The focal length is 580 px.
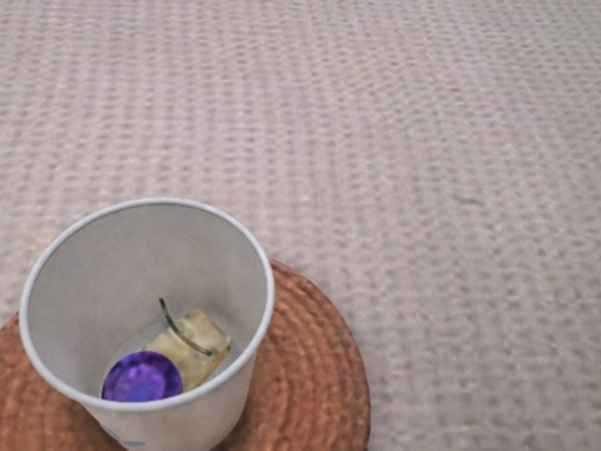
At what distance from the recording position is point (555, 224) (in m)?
0.308

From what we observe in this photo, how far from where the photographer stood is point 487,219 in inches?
12.11

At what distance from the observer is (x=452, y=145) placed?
341 millimetres

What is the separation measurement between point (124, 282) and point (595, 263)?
22.9 cm

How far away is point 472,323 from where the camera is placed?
26.8cm

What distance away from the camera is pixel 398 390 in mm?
246

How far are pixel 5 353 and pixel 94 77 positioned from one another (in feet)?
0.609

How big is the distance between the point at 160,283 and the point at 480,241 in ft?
0.537

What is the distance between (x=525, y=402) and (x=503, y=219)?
0.333 feet

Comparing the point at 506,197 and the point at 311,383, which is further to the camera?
the point at 506,197

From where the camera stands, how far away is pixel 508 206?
31.5cm

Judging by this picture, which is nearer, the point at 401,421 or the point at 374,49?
the point at 401,421

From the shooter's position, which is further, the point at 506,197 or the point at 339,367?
the point at 506,197

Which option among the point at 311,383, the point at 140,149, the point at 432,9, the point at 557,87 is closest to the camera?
the point at 311,383

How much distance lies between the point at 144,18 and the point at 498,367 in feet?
1.036

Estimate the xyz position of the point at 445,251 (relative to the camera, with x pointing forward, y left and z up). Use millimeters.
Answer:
(293, -73, -13)

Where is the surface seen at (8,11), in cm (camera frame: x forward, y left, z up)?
(39.3, 19.3, 14.1)

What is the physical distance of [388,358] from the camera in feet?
0.834

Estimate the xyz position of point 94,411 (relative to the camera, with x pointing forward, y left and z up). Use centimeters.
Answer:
(17.1, 5.9, -5.4)

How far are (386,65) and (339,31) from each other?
0.151 feet

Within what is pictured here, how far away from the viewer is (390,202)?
1.020 ft

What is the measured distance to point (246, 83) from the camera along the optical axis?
0.364 metres

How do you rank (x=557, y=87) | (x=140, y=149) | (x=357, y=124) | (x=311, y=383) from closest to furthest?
1. (x=311, y=383)
2. (x=140, y=149)
3. (x=357, y=124)
4. (x=557, y=87)
